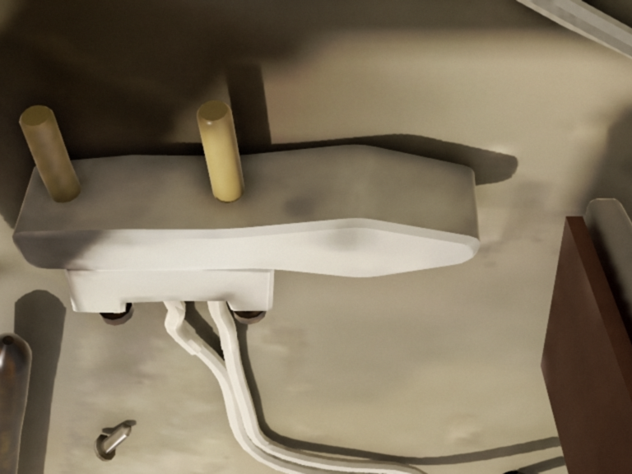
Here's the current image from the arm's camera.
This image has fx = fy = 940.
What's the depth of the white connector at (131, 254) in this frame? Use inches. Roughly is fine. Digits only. 5
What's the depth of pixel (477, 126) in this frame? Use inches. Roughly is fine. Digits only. 5
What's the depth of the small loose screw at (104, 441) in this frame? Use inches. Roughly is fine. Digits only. 8
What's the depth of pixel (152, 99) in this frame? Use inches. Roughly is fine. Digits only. 5
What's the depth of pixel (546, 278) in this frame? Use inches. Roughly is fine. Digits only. 6
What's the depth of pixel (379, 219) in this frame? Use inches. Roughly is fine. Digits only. 4
